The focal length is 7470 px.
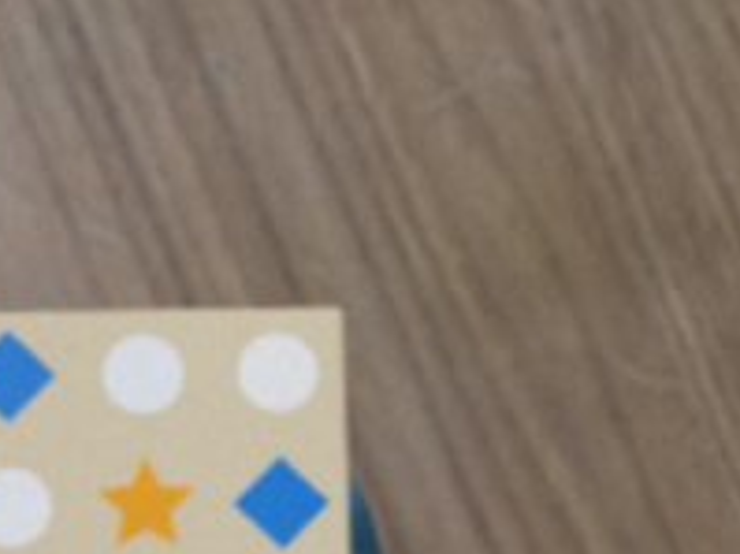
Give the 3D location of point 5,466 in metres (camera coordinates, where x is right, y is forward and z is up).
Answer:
(-0.051, 1.037, -0.026)

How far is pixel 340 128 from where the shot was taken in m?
1.272

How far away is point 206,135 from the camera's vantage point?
1.270 meters

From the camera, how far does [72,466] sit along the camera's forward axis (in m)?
1.037

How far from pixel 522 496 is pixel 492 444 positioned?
0.010 meters

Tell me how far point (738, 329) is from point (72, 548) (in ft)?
0.840

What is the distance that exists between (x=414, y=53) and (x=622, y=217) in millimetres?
45

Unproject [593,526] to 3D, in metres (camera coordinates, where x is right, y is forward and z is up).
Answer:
(0.038, 1.256, -0.042)

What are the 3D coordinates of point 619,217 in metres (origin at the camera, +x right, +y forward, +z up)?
(0.042, 1.271, 0.010)

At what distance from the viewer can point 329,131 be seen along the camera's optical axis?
50.06 inches

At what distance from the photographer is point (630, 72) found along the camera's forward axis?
1278mm

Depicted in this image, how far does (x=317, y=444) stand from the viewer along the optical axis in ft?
3.414

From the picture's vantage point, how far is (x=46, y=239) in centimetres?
126.3

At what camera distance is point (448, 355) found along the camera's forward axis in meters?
1.262

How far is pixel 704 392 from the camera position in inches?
49.74
